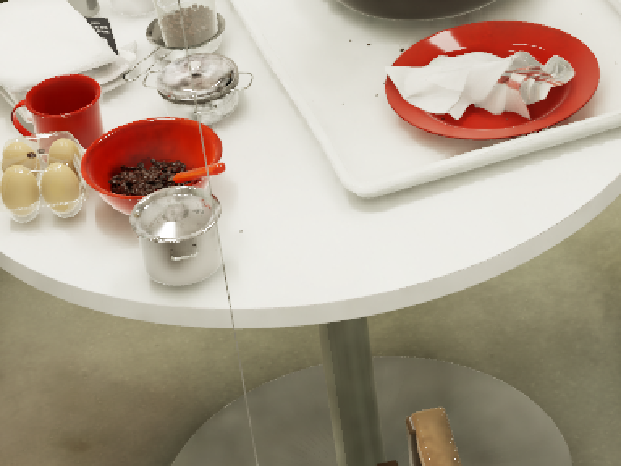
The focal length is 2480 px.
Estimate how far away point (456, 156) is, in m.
2.818
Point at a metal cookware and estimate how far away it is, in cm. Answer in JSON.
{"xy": [190, 206], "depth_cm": 271.8}
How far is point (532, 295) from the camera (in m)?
3.793
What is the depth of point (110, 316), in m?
3.853
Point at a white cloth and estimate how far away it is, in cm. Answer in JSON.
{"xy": [484, 76], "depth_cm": 291.5}
